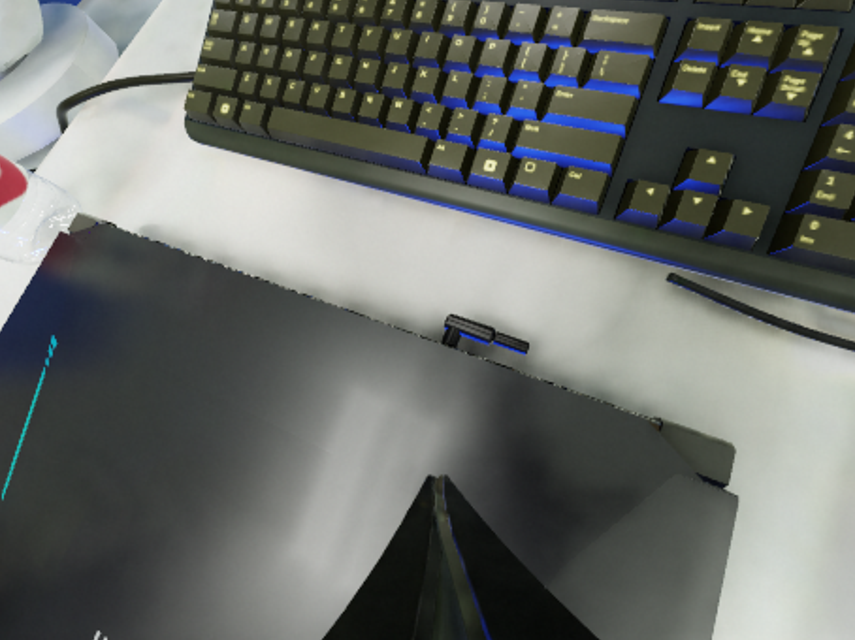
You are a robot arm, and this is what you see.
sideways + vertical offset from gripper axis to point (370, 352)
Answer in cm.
left 2.5 and up 1.7

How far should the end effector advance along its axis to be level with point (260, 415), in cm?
6.3

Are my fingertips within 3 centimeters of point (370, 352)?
No.

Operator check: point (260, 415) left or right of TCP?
left

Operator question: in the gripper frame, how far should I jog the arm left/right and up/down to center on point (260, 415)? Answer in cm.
left 7.3 and down 1.0

